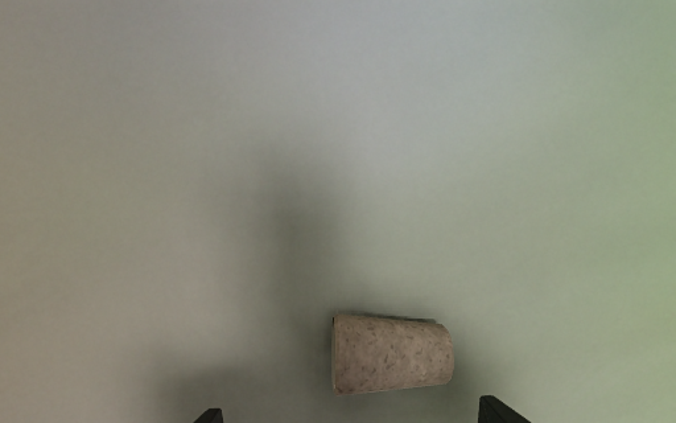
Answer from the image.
> What's the depth to the spot at x=642, y=175?
About 12 centimeters
> What's the depth to the spot at x=13, y=294?
About 14 centimeters
> What's the depth to the cork stopper at x=357, y=354?
About 11 centimeters
> What's the depth to the spot at x=454, y=245?
About 13 centimeters
> What's the depth to the spot at x=255, y=213?
About 13 centimeters
